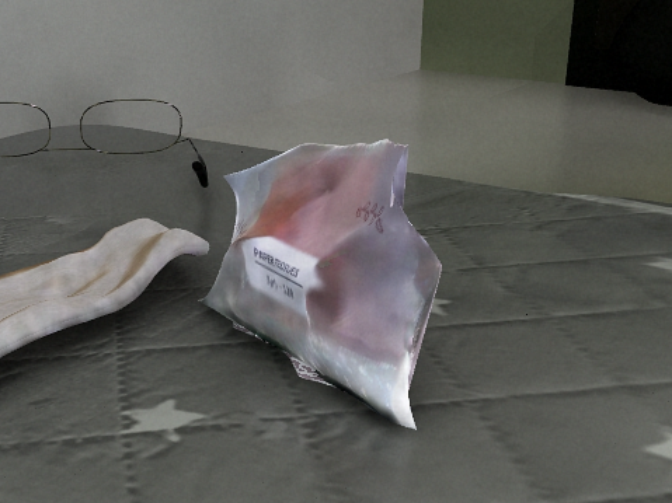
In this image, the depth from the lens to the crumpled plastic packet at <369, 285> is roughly 0.26 meters.
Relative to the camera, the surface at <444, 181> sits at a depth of 0.49 meters.
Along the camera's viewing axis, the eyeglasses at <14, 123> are 0.51 meters out.
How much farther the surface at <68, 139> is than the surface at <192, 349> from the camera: 0.29 meters.
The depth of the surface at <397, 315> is 0.25 meters.
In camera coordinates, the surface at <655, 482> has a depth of 0.23 meters.
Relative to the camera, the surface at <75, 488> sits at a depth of 0.22 meters.
